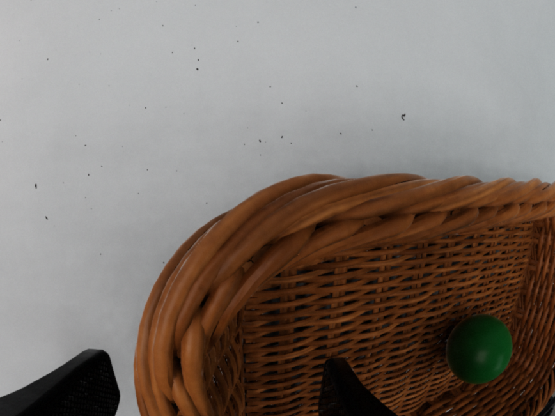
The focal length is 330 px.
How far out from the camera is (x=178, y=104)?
0.108m

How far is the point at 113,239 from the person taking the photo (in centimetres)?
10.8

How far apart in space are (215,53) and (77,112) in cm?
5.3

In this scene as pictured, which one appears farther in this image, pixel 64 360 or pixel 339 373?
pixel 64 360

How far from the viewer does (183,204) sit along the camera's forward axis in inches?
4.55

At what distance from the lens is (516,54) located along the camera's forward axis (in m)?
0.177

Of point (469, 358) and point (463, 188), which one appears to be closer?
point (463, 188)

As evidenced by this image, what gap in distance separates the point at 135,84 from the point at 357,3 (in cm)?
10.1

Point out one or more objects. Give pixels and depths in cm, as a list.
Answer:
- brown wicker basket [177, 366]: 5.2 cm
- green ball [474, 338]: 14.7 cm

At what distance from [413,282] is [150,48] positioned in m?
0.156

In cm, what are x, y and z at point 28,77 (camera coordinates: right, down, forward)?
(-8.6, -4.7, 8.5)

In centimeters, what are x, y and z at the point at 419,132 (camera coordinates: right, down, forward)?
(7.0, -3.8, 15.0)

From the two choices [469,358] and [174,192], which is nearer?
[174,192]

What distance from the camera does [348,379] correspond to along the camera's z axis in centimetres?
7.3

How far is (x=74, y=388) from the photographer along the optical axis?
6.4 cm

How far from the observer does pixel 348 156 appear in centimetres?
13.7

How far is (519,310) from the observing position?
0.218 m

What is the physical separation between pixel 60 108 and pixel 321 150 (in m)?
0.101
